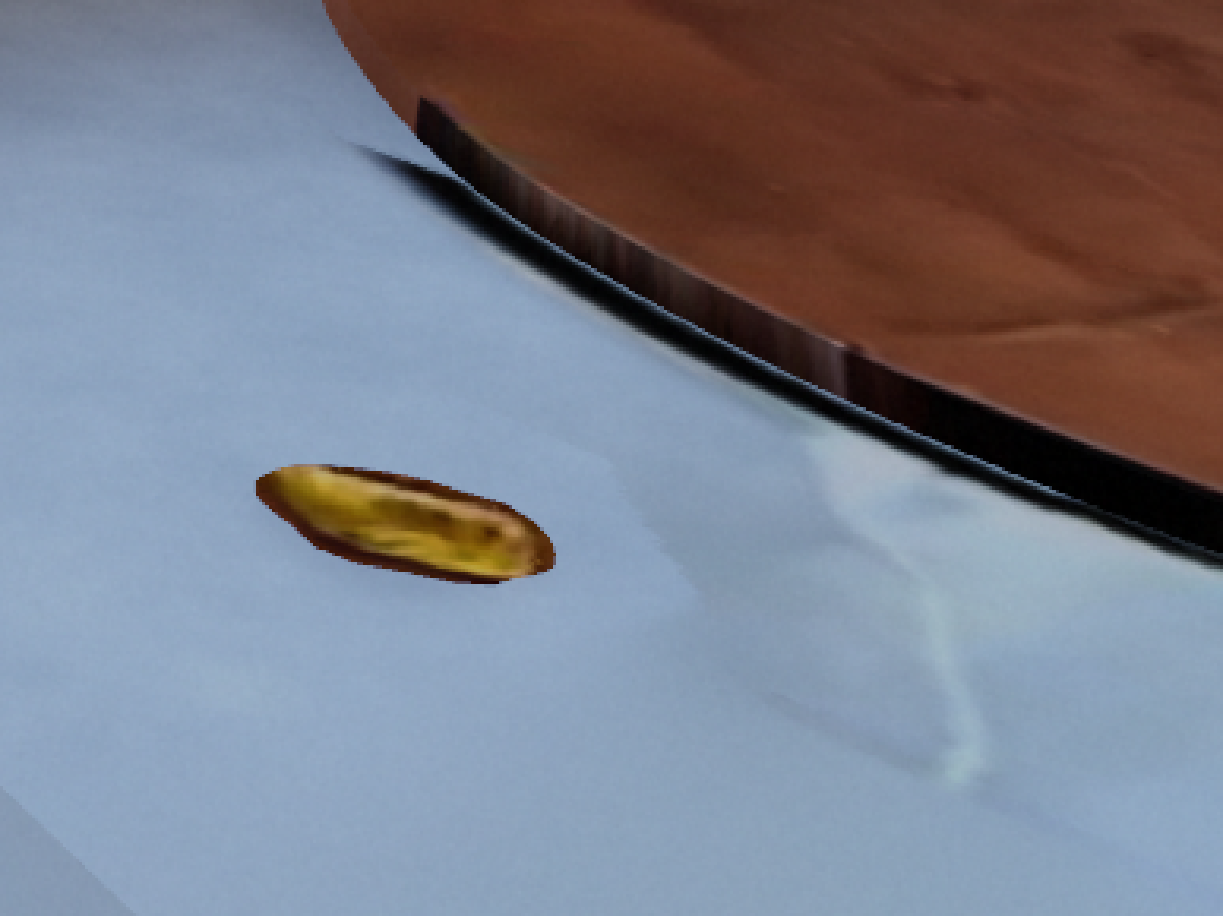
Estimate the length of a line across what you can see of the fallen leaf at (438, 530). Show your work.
Real size: about 3.7 cm
Edge pixels: (256, 494), (555, 554)
Size in the image = sqrt((555 - 256)^2 + (554 - 494)^2) = 305 px
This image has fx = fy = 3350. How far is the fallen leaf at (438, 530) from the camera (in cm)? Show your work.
Depth = focal length * real size / size in the image = 3350 * 3.7 / 305 = 40.6 cm
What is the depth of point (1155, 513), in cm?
43.1
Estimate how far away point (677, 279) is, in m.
0.470
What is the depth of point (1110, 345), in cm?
46.6
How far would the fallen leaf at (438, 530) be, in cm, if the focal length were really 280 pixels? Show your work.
Depth = focal length * real size / size in the image = 280 * 3.7 / 305 = 3.4 cm
